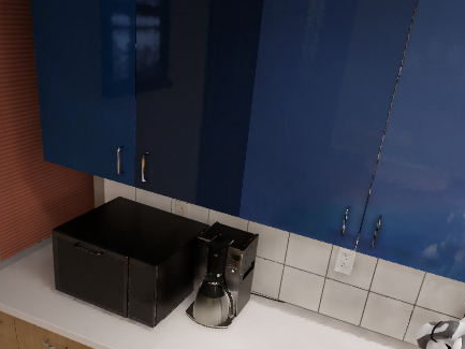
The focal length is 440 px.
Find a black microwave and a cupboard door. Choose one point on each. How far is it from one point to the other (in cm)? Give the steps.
Black microwave: pixel (136, 267), depth ≈ 171.3 cm
Cupboard door: pixel (103, 87), depth ≈ 159.2 cm
Gap in the image plane ≈ 66.9 cm
Depth gap = 171.3 − 159.2 = 12.1 cm
Straight-line distance = √(gap in the image plane² + depth gap²) = √(66.9² + 12.1²) = 68.0 cm
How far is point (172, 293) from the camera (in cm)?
187.3
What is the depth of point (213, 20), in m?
1.376
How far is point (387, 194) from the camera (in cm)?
139.7
